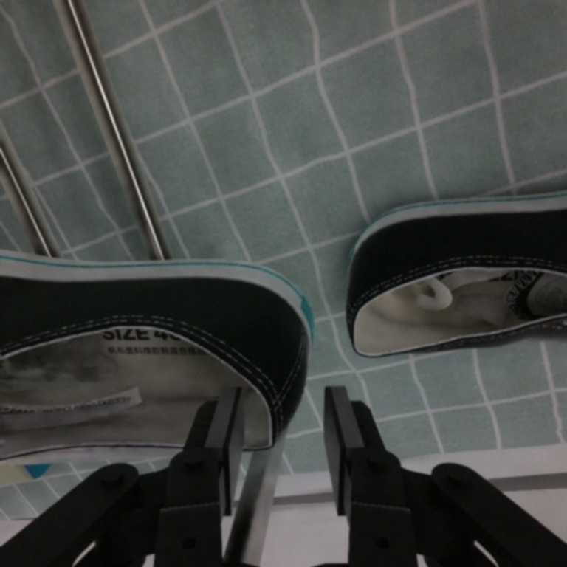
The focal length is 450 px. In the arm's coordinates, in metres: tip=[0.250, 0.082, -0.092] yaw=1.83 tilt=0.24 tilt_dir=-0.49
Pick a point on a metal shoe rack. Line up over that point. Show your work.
Metal shoe rack: pixel (129, 175)
Going straight down, the gripper lands at: (286, 412)
Gap right in the image ≈ -0.084 m
Gap up in the image ≈ 0.063 m
Image right, in the arm's axes = (cos(yaw), sin(yaw)) = (cos(1.83), sin(1.83)) = (-0.256, 0.967)
Image up, in the arm's axes = (-sin(yaw), cos(yaw)) = (-0.967, -0.256)
Move = gap right × image right + gap up × image up = -0.084 × (-0.256, 0.967) + 0.063 × (-0.967, -0.256) = (-0.039, -0.097) m
New position = tip + move = (0.250, 0.082) + (-0.039, -0.097) = (0.211, -0.015) m
Length of the move = √((-0.039)² + (-0.097)²) = 0.105 m
Already lined up (within 0.02 m)? 0.105 ≥ 0.02, so no
